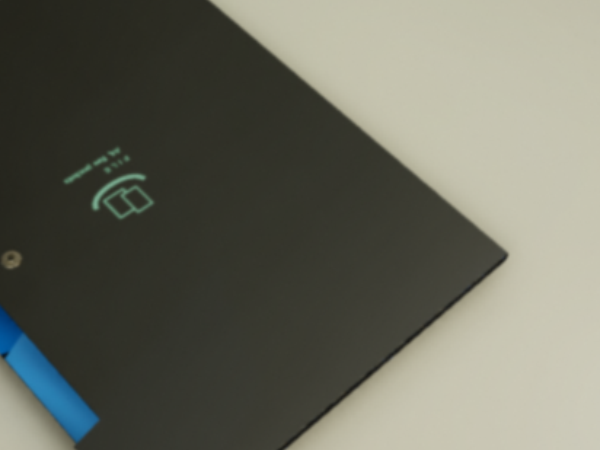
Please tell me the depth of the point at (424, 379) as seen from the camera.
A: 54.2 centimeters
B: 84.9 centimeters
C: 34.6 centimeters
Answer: A
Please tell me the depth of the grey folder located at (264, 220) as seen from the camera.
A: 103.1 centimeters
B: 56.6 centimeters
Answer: B
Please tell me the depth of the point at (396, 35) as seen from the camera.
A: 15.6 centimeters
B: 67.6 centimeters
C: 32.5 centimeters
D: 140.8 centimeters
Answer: B
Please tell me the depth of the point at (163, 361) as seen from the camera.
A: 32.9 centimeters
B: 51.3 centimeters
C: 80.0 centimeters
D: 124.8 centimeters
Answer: B
